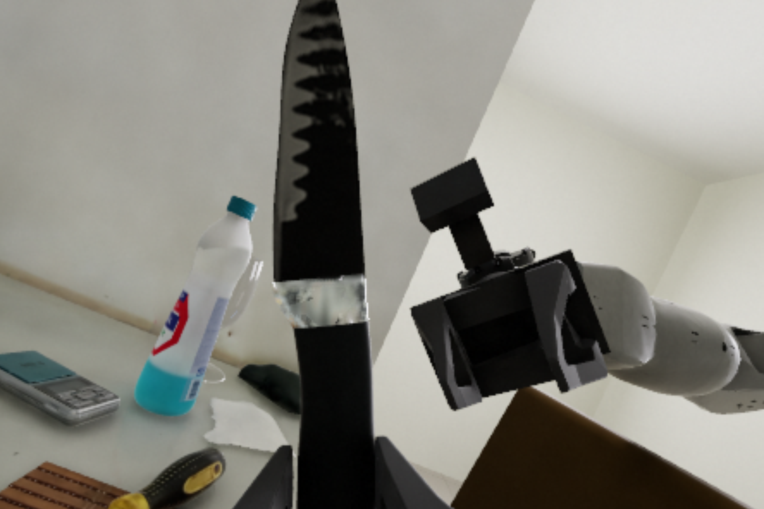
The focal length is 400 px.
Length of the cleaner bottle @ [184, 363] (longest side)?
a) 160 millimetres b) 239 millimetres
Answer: b
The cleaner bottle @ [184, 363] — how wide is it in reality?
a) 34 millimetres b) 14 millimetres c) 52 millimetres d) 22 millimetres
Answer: c
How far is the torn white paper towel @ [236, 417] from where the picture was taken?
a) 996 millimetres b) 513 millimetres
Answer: b
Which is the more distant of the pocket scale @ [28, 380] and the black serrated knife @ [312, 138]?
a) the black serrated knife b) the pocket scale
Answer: b
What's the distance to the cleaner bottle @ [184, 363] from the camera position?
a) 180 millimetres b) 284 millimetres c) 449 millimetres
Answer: c
